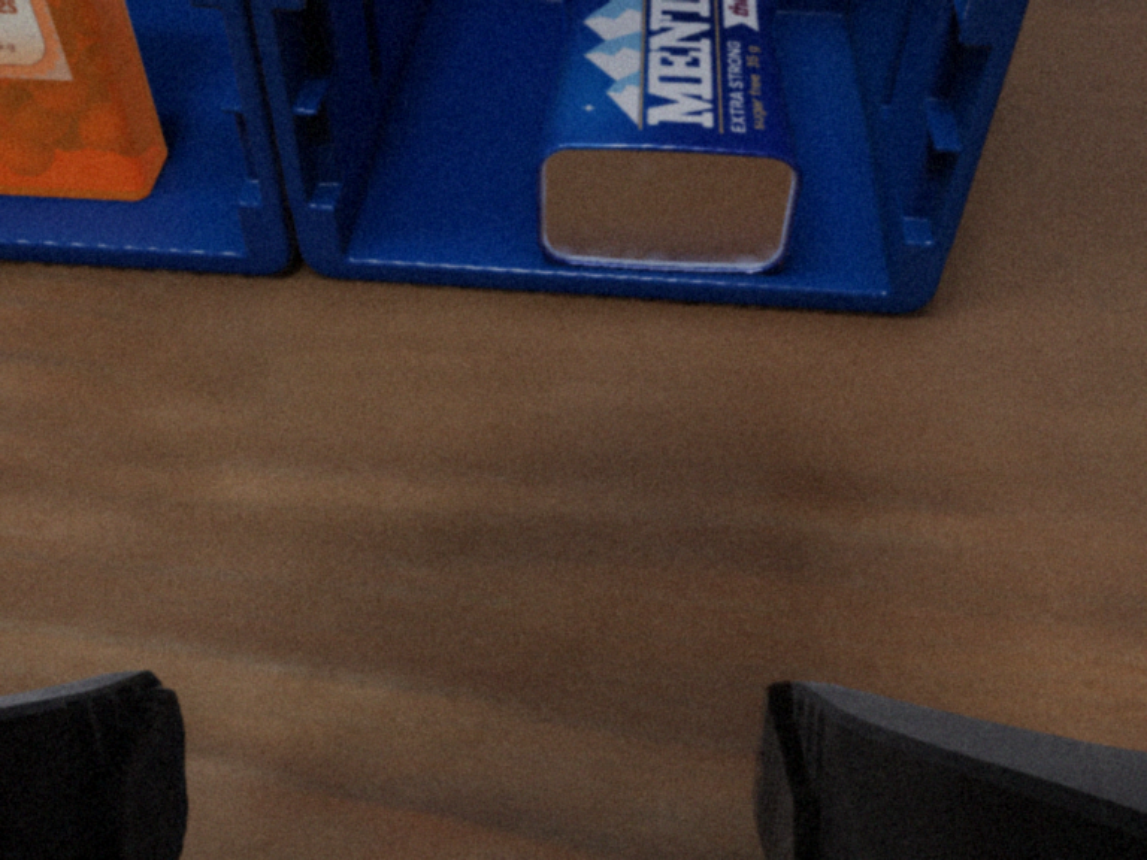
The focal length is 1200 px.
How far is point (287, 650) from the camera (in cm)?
14.8
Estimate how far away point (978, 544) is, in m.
0.160
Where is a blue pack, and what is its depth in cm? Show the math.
Location: (723, 163)
Endpoints: (540, 137), (796, 137)
Apparent span = 796 − 540 = 256 px
Actual span ≈ 3.7 cm
Depth = focal length × actual span / apparent span = 1200 × 3.7 / 256 = 17.3 cm
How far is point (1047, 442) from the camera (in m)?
0.171
